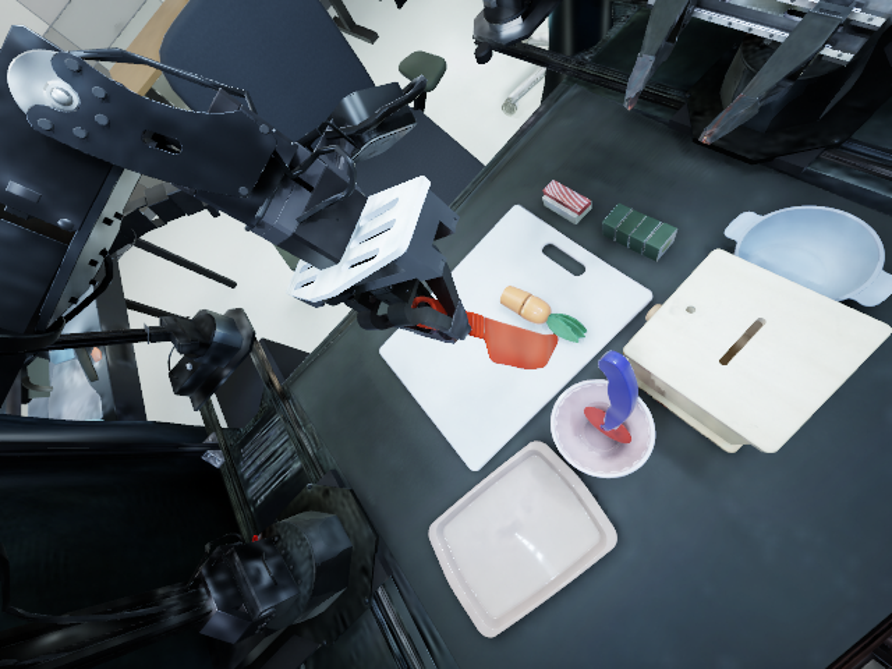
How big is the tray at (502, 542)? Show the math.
True size ≈ 22.7 cm
Edge pixels: (451, 586), (585, 486)
Apparent size = sqrt((585 - 451)^2 + (586 - 486)^2) = 167 px
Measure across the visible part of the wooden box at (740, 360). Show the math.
True size ≈ 18.4 cm
Edge pixels: (692, 427), (797, 284)
Apparent size = sqrt((797 - 692)^2 + (427 - 284)^2) = 177 px
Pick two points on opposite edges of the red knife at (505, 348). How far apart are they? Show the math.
True size ≈ 4.0 cm
Edge pixels: (501, 365), (512, 325)
Apparent size = sqrt((512 - 501)^2 + (365 - 325)^2) = 41 px
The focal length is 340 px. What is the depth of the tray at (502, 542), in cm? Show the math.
Distance from the camera = focal length * true size / apparent size = 340 * 22.7 / 167 = 46.2 cm
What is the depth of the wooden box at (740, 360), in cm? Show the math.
Distance from the camera = focal length * true size / apparent size = 340 * 18.4 / 177 = 35.3 cm
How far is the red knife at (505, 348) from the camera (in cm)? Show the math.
Distance from the camera = focal length * true size / apparent size = 340 * 4.0 / 41 = 33.2 cm
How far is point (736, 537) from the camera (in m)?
0.371
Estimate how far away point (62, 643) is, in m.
0.263
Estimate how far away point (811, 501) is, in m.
0.356
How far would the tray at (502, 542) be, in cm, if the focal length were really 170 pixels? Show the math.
Distance from the camera = focal length * true size / apparent size = 170 * 22.7 / 167 = 23.1 cm
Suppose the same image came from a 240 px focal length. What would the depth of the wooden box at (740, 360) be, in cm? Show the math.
Distance from the camera = focal length * true size / apparent size = 240 * 18.4 / 177 = 24.9 cm
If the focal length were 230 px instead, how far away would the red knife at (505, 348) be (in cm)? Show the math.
Distance from the camera = focal length * true size / apparent size = 230 * 4.0 / 41 = 22.4 cm
